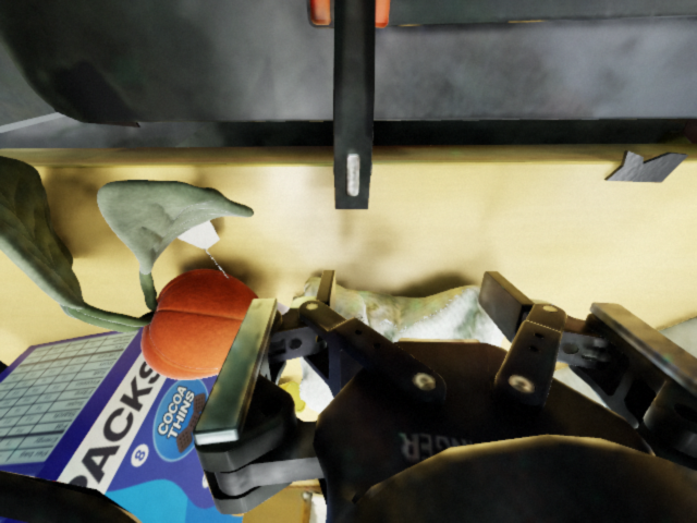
Camera-to-pixel <625, 161> range? Write numbers in words.
One hundred fifty-four millimetres.
Estimate how far from the lens the plush toy at pixel <212, 313> is. Write numbers in words.
One hundred sixty-three millimetres.
Camera-to-pixel <533, 194> range? Write numbers in words.
One hundred seventy-two millimetres.
Kindly provide the distance between the plush toy at pixel <212, 313> and pixel <584, 425>. Write numbers in words.
One hundred seventy-one millimetres.
